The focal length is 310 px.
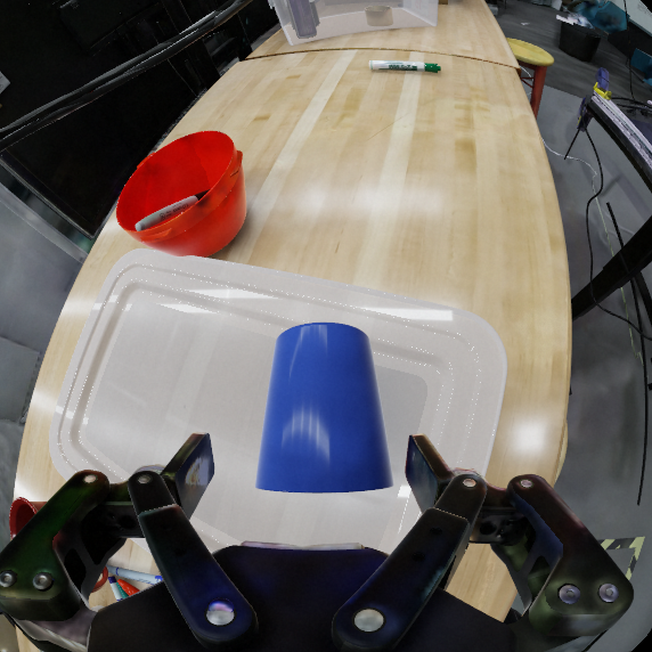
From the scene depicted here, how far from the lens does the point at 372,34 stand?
1.569 ft

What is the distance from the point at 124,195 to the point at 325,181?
0.716 feet

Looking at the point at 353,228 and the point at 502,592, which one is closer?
the point at 502,592

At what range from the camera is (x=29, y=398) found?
114.3 centimetres

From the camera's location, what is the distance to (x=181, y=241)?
25.0 cm

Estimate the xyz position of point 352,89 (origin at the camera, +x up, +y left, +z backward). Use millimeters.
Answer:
(360, -44, -384)

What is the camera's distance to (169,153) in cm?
28.4

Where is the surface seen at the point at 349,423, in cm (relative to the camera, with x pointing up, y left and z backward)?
(-4.9, -1.2, -15.3)

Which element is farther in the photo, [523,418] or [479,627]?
[523,418]

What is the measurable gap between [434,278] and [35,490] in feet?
1.758

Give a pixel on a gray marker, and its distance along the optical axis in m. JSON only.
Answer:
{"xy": [155, 220], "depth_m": 0.237}

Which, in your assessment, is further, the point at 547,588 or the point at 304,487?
the point at 304,487

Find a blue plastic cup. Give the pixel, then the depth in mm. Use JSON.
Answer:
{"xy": [326, 375], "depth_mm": 165}

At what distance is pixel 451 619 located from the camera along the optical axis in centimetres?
3.8

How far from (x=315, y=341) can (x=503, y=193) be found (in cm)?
26.4

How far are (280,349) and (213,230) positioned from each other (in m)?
0.146

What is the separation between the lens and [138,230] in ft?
0.736

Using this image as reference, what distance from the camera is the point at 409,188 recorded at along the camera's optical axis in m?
0.295

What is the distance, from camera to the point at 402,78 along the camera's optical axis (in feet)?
1.253
